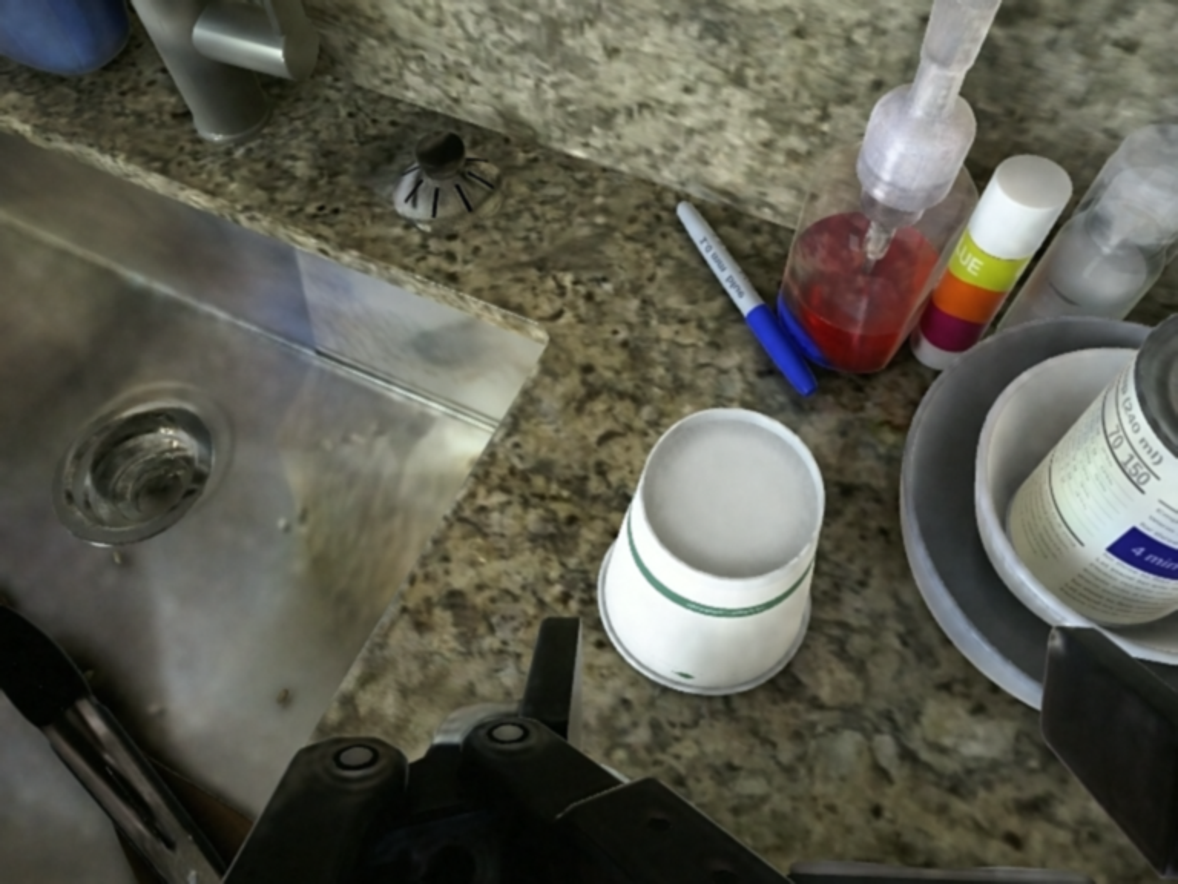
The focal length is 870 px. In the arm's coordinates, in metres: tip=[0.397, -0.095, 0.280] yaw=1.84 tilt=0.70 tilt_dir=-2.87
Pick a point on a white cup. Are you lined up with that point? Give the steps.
White cup: at (724, 628)
Going straight down, the gripper lands at: (705, 777)
Error right in the picture ≈ 0.003 m
Error up in the picture ≈ 0.042 m
Picture right, in the arm's axes = (cos(yaw), sin(yaw)) = (cos(1.84), sin(1.84)) = (-0.266, 0.964)
Picture up, in the arm's axes = (-sin(yaw), cos(yaw)) = (-0.964, -0.266)
Move = error right · picture right + error up · picture up = 0.003 · (-0.266, 0.964) + 0.042 · (-0.964, -0.266) = (-0.041, -0.008) m
New position = tip + move = (0.397, -0.095) + (-0.041, -0.008) = (0.356, -0.103) m
Distance to move = √((-0.041)² + (-0.008)²) = 0.042 m
Lined up (within 0.02 m)? 0.042 ≥ 0.02, so no
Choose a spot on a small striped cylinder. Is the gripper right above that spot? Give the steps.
Small striped cylinder: at (936, 338)
Going straight down, the gripper lands at: (705, 777)
Error right in the picture ≈ 0.114 m
Error up in the picture ≈ 0.196 m
Picture right, in the arm's axes = (cos(yaw), sin(yaw)) = (cos(1.84), sin(1.84)) = (-0.266, 0.964)
Picture up, in the arm's axes = (-sin(yaw), cos(yaw)) = (-0.964, -0.266)
Move = error right · picture right + error up · picture up = 0.114 · (-0.266, 0.964) + 0.196 · (-0.964, -0.266) = (-0.219, 0.058) m
New position = tip + move = (0.397, -0.095) + (-0.219, 0.058) = (0.178, -0.037) m
Distance to move = √((-0.219)² + 0.058²) = 0.227 m
Lined up (within 0.02 m)? 0.227 ≥ 0.02, so no
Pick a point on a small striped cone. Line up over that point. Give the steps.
Small striped cone: at (465, 177)
Going straight down, the gripper lands at: (705, 777)
Error right in the picture ≈ -0.122 m
Error up in the picture ≈ 0.306 m
Picture right, in the arm's axes = (cos(yaw), sin(yaw)) = (cos(1.84), sin(1.84)) = (-0.266, 0.964)
Picture up, in the arm's axes = (-sin(yaw), cos(yaw)) = (-0.964, -0.266)
Move = error right · picture right + error up · picture up = -0.122 · (-0.266, 0.964) + 0.306 · (-0.964, -0.266) = (-0.263, -0.199) m
New position = tip + move = (0.397, -0.095) + (-0.263, -0.199) = (0.134, -0.294) m
Distance to move = √((-0.263)² + (-0.199)²) = 0.330 m
Lined up before moving (within 0.02 m)? 0.330 ≥ 0.02, so no
